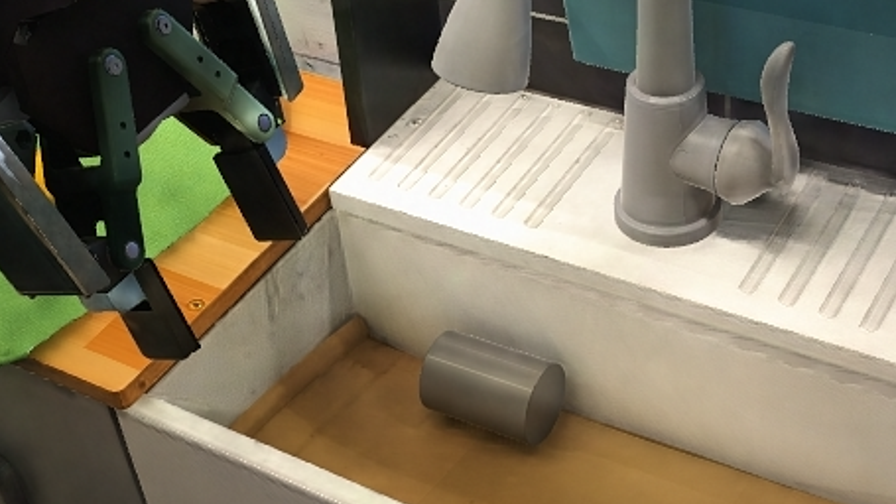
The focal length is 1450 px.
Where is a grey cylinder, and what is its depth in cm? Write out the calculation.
Pixel: (509, 378)
Endpoints: (423, 364), (561, 410)
Span in the image = sqrt((561 - 423)^2 + (410 - 364)^2) = 145 px
Real span ≈ 7.2 cm
Depth = focal length * real span / span in the image = 1450 * 7.2 / 145 = 72.0 cm
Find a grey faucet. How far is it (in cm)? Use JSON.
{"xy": [495, 36], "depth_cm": 54.8}
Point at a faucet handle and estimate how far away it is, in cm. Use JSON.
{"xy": [743, 162], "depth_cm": 62.5}
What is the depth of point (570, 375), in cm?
72.4
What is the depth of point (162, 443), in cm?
64.9
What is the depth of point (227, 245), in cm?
71.4
